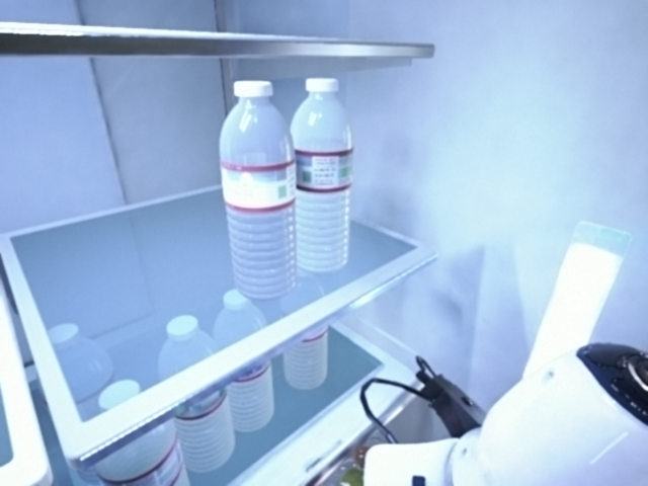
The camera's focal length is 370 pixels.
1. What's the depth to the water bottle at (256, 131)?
About 11.4 in
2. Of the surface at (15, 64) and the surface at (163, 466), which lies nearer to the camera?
The surface at (163, 466)
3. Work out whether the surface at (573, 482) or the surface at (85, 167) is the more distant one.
The surface at (85, 167)
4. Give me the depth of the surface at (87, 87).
About 19.9 in
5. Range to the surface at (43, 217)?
About 20.5 in
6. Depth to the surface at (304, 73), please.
About 21.4 in
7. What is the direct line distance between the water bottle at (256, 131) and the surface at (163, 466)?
About 11.2 in
